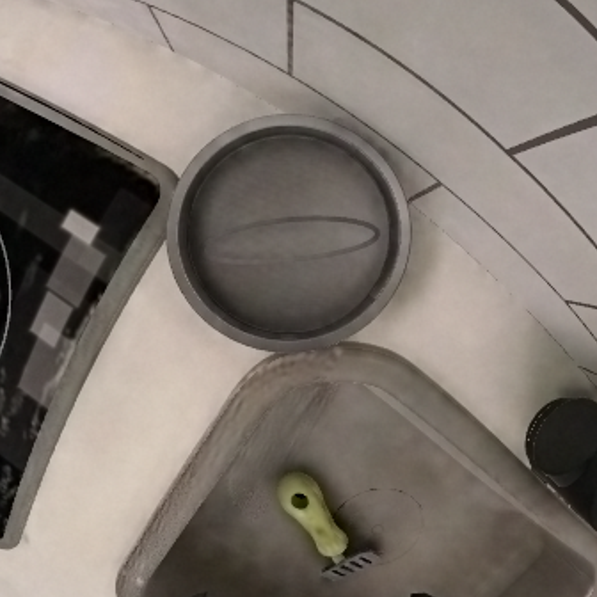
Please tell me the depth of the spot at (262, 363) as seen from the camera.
14.4 cm or so.
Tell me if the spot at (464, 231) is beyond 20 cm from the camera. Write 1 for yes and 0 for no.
0
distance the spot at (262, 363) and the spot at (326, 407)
About 8.6 cm.
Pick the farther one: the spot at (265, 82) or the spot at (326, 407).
The spot at (326, 407), I'd say.
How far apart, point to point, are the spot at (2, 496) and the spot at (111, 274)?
Around 11.5 cm.
